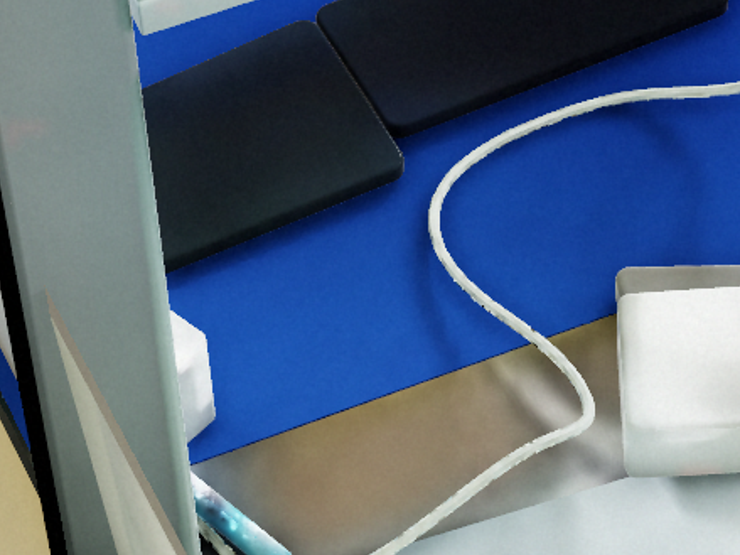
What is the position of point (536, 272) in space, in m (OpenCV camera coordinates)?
(0.067, -0.002, 1.358)

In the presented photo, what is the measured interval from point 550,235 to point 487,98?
74 millimetres

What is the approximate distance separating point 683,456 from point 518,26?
238mm

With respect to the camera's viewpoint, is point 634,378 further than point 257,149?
No

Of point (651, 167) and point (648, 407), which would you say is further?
point (651, 167)

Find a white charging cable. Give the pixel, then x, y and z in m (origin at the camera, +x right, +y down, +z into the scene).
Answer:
(466, 491), at (0.035, 0.079, 1.244)

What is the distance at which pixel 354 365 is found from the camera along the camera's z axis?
1.33m

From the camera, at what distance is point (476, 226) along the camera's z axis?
137.5cm

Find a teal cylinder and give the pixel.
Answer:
(226, 515)

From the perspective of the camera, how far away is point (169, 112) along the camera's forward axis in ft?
4.62

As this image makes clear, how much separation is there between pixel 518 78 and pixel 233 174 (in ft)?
0.42

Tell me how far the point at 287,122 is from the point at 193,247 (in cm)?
7.6

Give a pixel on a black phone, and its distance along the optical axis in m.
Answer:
(282, 147), 1.393 m

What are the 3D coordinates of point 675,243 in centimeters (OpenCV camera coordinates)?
(12.3, -1.4, 136.5)

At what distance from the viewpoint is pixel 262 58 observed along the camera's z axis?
56.11 inches

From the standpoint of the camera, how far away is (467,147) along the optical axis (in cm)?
140.2

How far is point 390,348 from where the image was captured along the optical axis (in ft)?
4.38

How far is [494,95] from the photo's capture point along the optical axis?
1410mm

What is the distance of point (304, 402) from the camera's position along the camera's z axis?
132.1 centimetres
